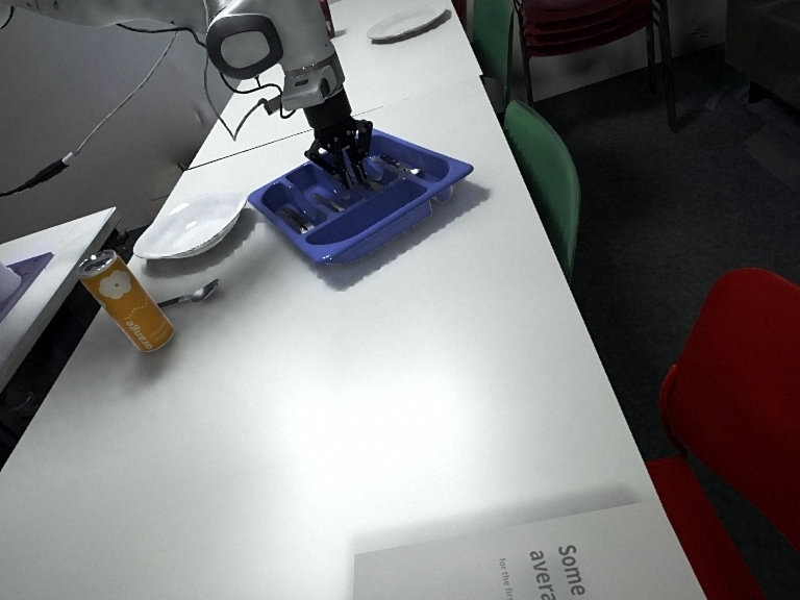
What would you say the width of the orange drink can is?
=> Best guess: 6 cm.
The orange drink can length?
=> I make the orange drink can about 15 cm.
Report the point-to-point distance between the white plate at (406, 21) and the orange drink can at (130, 300).
=> Roughly 142 cm in a straight line.
